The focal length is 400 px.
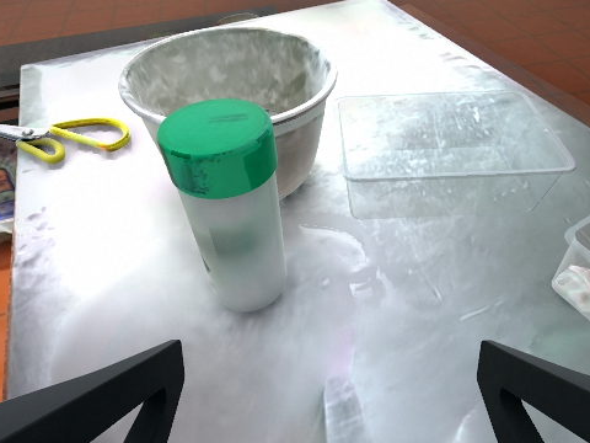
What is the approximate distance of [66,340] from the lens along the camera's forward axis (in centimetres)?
30.8

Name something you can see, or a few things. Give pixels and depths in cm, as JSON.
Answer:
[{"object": "empty clear plastic box", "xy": [436, 155], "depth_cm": 42.4}, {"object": "yellow handled scissors", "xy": [26, 137], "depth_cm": 47.7}, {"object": "green capped shaker", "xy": [255, 222], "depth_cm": 24.6}]

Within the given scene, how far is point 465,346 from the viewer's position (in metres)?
0.283

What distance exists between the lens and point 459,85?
518 millimetres

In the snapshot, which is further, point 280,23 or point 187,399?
point 280,23

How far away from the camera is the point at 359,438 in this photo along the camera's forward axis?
24.9 cm

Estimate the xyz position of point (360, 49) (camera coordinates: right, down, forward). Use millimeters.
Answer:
(99, -256, 597)

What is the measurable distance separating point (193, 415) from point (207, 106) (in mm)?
195

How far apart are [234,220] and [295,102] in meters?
0.237

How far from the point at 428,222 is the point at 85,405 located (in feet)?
1.088

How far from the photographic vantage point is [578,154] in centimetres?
41.4

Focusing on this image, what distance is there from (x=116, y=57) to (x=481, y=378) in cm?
66.1

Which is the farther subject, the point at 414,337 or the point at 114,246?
the point at 114,246

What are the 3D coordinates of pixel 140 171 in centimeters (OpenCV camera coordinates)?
(-16.2, -5.2, 43.5)

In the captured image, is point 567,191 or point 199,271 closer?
point 199,271

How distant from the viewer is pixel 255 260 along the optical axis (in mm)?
269

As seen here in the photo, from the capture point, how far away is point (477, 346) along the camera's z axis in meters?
0.283

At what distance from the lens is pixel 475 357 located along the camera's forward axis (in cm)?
27.8
